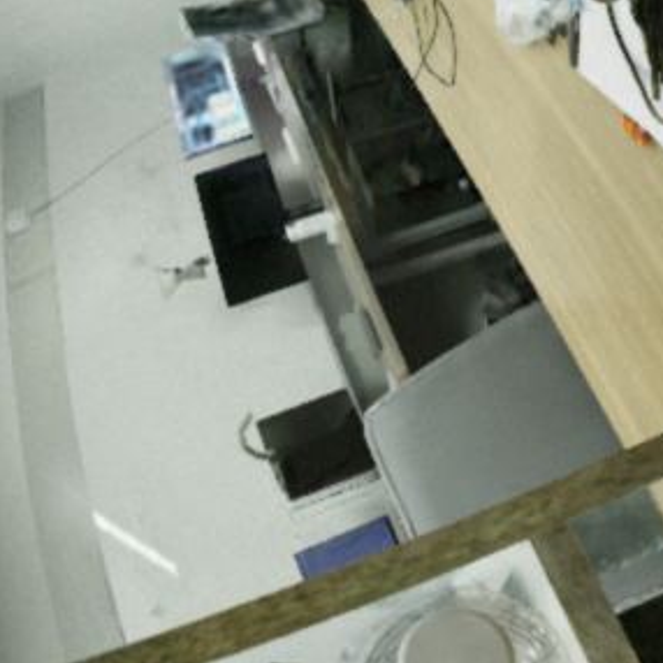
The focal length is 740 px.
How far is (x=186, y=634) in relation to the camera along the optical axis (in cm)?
18.5

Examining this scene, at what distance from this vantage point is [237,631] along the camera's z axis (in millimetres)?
184

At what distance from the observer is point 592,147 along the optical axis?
28.50 inches

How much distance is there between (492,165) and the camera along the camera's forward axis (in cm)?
105.1

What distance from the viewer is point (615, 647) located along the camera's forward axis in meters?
0.168

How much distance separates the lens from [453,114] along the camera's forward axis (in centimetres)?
115.3
